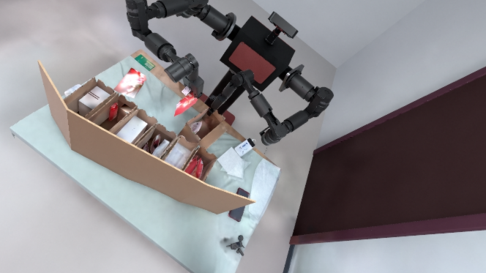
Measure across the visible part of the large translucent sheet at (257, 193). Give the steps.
True size ≈ 34.7 cm
Opposite edges: (250, 212), (271, 162)
Apparent size = √((271 − 250)² + (212 − 162)²) = 54 px
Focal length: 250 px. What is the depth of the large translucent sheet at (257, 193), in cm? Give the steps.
Depth = focal length × true size ÷ apparent size = 250 × 34.7 ÷ 54 = 160.6 cm
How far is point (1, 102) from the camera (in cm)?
154.5
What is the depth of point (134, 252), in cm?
151.5
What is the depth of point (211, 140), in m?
1.370
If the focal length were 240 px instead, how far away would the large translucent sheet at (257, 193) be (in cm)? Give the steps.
Depth = focal length × true size ÷ apparent size = 240 × 34.7 ÷ 54 = 154.2 cm
